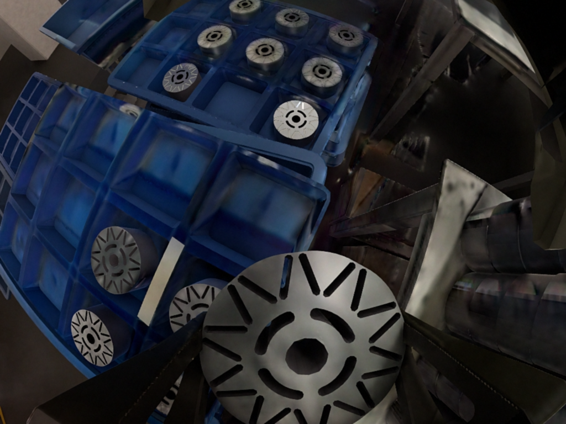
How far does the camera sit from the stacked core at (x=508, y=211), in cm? approx. 15.9 cm
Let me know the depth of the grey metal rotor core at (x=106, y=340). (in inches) approx. 8.5 in
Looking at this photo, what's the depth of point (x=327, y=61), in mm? approx. 406 mm
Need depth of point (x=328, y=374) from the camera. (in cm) approx. 7.3 cm
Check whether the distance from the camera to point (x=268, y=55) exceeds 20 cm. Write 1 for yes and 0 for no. 1
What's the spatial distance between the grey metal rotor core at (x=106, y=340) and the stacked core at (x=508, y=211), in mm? approx. 446 mm
